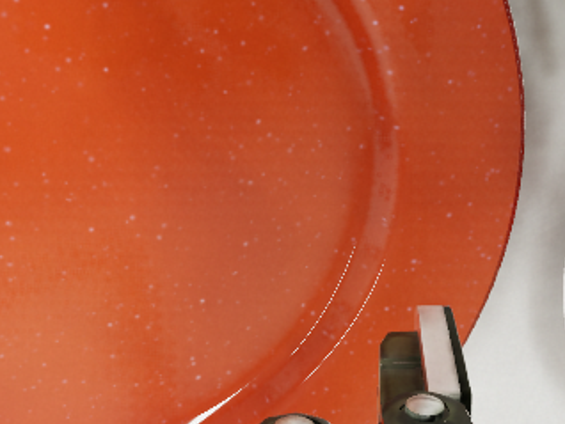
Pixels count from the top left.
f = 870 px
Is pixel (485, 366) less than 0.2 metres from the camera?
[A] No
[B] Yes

A

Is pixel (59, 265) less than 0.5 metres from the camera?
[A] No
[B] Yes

B

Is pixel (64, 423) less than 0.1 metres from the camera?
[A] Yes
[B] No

B

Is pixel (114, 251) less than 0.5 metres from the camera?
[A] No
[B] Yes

B

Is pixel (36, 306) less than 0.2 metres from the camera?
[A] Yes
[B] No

B

